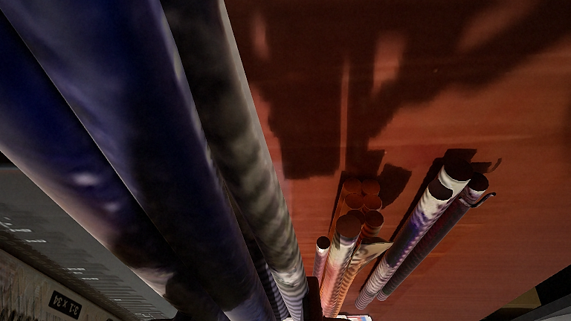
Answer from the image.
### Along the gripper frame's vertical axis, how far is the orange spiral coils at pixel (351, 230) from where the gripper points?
You'd move 1.9 cm up.

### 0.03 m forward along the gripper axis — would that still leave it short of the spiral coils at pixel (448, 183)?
yes

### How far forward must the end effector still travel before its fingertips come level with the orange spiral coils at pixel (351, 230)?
About 3.1 cm, forward only.

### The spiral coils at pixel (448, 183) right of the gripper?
yes

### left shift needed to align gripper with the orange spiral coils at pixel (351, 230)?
no

